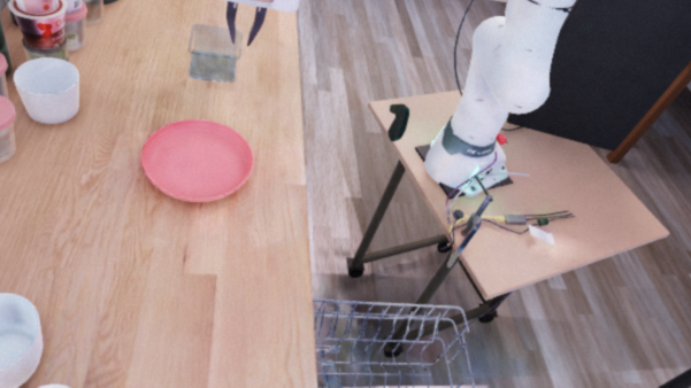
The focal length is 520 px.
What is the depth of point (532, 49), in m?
0.98
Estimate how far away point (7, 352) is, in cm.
66.6
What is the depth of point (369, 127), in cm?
255.8
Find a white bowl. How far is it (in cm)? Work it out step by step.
Location: (54, 82)
Opposite edges: (45, 57), (45, 122)
Span in pixels = 122 - 57 = 65 px
Real span: about 12.2 cm
Distance = focal length * real span / span in pixels = 520 * 12.2 / 65 = 97.6 cm
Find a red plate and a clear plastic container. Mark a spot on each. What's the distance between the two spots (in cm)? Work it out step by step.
Red plate: at (184, 157), depth: about 96.1 cm
Clear plastic container: at (208, 66), depth: about 110.5 cm
Difference in the image plane: about 19.0 cm
Depth difference = 110.5 - 96.1 = 14.4 cm
Straight-line distance = sqrt(difference in the image plane^2 + depth difference^2) = sqrt(19.0^2 + 14.4^2) = 23.8 cm
